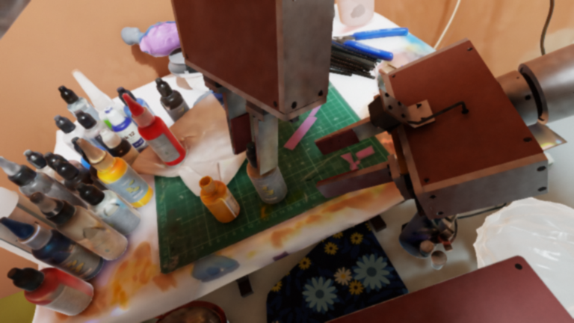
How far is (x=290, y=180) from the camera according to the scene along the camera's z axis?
1.273 feet

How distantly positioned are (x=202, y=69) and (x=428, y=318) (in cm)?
61.0

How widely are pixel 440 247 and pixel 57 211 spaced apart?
3.271ft

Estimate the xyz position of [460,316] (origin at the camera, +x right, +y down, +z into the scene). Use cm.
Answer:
(32.7, 29.3, 59.5)

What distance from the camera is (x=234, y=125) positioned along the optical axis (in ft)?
1.029

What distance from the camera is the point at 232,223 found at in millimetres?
368

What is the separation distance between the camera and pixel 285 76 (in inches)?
7.87

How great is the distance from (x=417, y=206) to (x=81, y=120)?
456 millimetres

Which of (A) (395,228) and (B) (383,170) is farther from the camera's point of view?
(A) (395,228)

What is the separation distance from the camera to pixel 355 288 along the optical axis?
959mm

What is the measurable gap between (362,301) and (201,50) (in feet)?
2.906

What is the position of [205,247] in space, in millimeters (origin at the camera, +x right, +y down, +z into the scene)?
(-92, 98, 356)

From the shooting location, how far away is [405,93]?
0.973 feet

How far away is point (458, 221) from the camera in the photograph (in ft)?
3.337

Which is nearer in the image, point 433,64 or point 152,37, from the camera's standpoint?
point 433,64

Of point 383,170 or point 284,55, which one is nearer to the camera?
point 284,55

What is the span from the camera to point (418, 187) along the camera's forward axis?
0.771 ft
